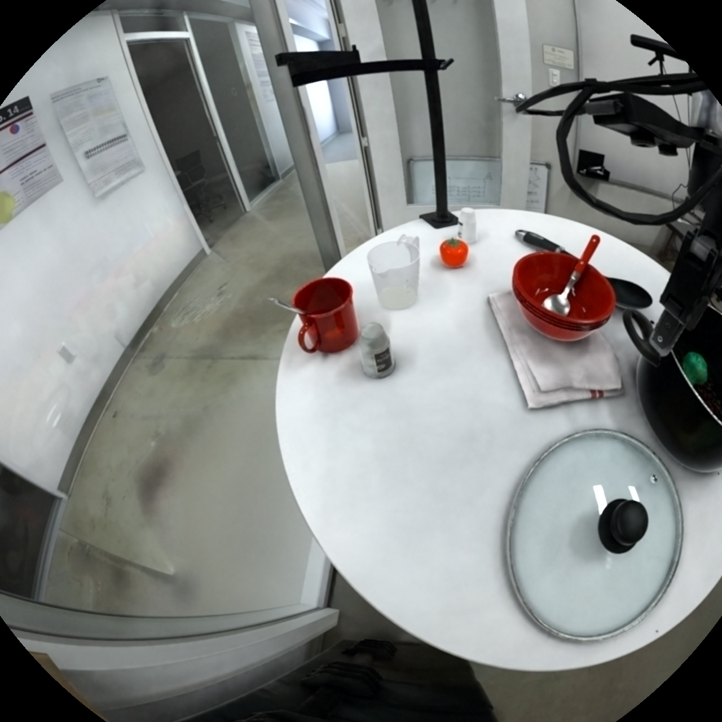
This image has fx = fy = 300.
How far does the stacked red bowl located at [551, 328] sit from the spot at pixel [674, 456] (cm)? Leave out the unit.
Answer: 25.2
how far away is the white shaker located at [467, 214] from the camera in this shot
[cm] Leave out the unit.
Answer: 53.5
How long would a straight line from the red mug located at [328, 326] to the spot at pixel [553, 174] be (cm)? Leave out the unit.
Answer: 196.5
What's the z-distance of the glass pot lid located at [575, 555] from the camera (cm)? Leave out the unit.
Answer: 19.5
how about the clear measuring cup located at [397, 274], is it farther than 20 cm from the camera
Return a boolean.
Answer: true
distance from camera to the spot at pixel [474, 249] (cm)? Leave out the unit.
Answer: 56.6
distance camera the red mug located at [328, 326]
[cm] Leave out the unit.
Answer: 40.0
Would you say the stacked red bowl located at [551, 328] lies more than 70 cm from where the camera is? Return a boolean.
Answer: false
